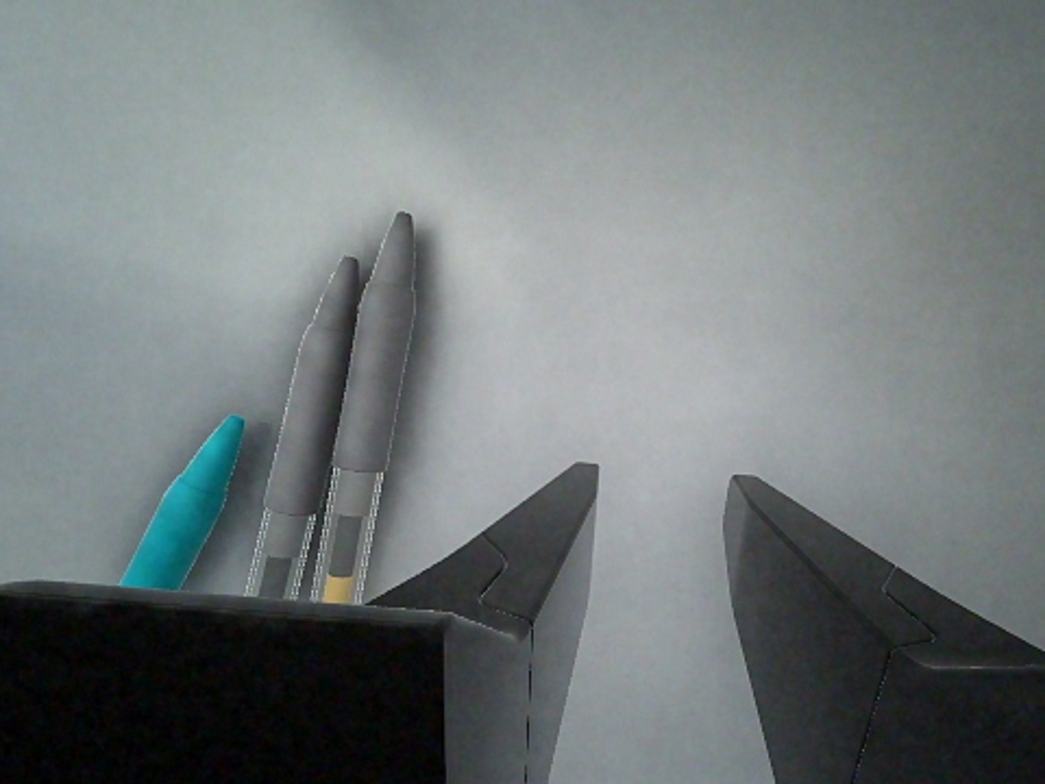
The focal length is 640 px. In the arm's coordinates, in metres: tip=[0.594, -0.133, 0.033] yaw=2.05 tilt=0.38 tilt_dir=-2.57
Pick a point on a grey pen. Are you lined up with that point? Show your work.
Grey pen: at (338, 534)
Where the gripper would land: (652, 474)
Gap right in the picture ≈ -0.067 m
Gap up in the picture ≈ -0.018 m
Picture right, in the arm's axes = (cos(yaw), sin(yaw)) = (cos(2.05), sin(2.05)) = (-0.461, 0.887)
Picture up, in the arm's axes = (-sin(yaw), cos(yaw)) = (-0.887, -0.461)
Move = gap right × picture right + gap up × picture up = -0.067 × (-0.461, 0.887) + (-0.018) × (-0.887, -0.461) = (0.047, -0.051) m
Target = tip + move = (0.594, -0.133) + (0.047, -0.051) = (0.641, -0.184) m
Distance to move = √(0.047² + (-0.051)²) = 0.069 m
Lined up (within 0.02 m)? 0.069 ≥ 0.02, so no
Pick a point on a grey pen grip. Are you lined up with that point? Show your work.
Grey pen grip: at (290, 488)
Where the gripper would land: (652, 474)
Gap right in the picture ≈ -0.078 m
Gap up in the picture ≈ -0.009 m
Picture right, in the arm's axes = (cos(yaw), sin(yaw)) = (cos(2.05), sin(2.05)) = (-0.461, 0.887)
Picture up, in the arm's axes = (-sin(yaw), cos(yaw)) = (-0.887, -0.461)
Move = gap right × picture right + gap up × picture up = -0.078 × (-0.461, 0.887) + (-0.009) × (-0.887, -0.461) = (0.044, -0.065) m
Target = tip + move = (0.594, -0.133) + (0.044, -0.065) = (0.638, -0.198) m
Distance to move = √(0.044² + (-0.065)²) = 0.078 m
Lined up (within 0.02 m)? 0.078 ≥ 0.02, so no
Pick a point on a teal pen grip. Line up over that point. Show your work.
Teal pen grip: at (194, 510)
Where the gripper would land: (652, 474)
Gap right in the picture ≈ -0.100 m
Gap up in the picture ≈ -0.016 m
Picture right, in the arm's axes = (cos(yaw), sin(yaw)) = (cos(2.05), sin(2.05)) = (-0.461, 0.887)
Picture up, in the arm's axes = (-sin(yaw), cos(yaw)) = (-0.887, -0.461)
Move = gap right × picture right + gap up × picture up = -0.100 × (-0.461, 0.887) + (-0.016) × (-0.887, -0.461) = (0.060, -0.081) m
Target = tip + move = (0.594, -0.133) + (0.060, -0.081) = (0.654, -0.214) m
Distance to move = √(0.060² + (-0.081)²) = 0.101 m
Lined up to begin with (within 0.02 m)? 0.101 ≥ 0.02, so no
